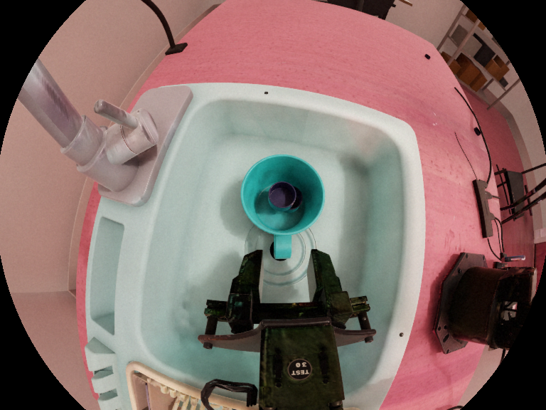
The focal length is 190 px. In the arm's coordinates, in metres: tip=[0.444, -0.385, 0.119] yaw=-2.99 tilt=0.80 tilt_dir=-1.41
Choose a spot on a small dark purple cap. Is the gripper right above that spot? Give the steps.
Small dark purple cap: pixel (283, 191)
Going straight down, the gripper lands at: (283, 259)
Gap right in the image ≈ -0.001 m
Gap up in the image ≈ 0.059 m
Image right, in the arm's axes = (cos(yaw), sin(yaw)) = (cos(-2.99), sin(-2.99)) = (-0.989, -0.151)
Image up, in the arm's axes = (-sin(yaw), cos(yaw)) = (0.151, -0.989)
Move = gap right × image right + gap up × image up = -0.001 × (-0.989, -0.151) + 0.059 × (0.151, -0.989) = (0.010, -0.058) m
New position = tip + move = (0.444, -0.385) + (0.010, -0.058) = (0.454, -0.443) m
Length of the move = √(0.010² + (-0.058)²) = 0.059 m
Lined up (within 0.02 m)? 0.059 ≥ 0.02, so no
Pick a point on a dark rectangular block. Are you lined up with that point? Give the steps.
Dark rectangular block: pixel (485, 213)
Going straight down, the gripper lands at: (283, 259)
Gap right in the image ≈ 0.366 m
Gap up in the image ≈ 0.038 m
Image right, in the arm's axes = (cos(yaw), sin(yaw)) = (cos(-2.99), sin(-2.99)) = (-0.989, -0.151)
Image up, in the arm's axes = (-sin(yaw), cos(yaw)) = (0.151, -0.989)
Move = gap right × image right + gap up × image up = 0.366 × (-0.989, -0.151) + 0.038 × (0.151, -0.989) = (-0.356, -0.093) m
New position = tip + move = (0.444, -0.385) + (-0.356, -0.093) = (0.088, -0.478) m
Length of the move = √((-0.356)² + (-0.093)²) = 0.368 m
Lined up (within 0.02 m)? 0.368 ≥ 0.02, so no
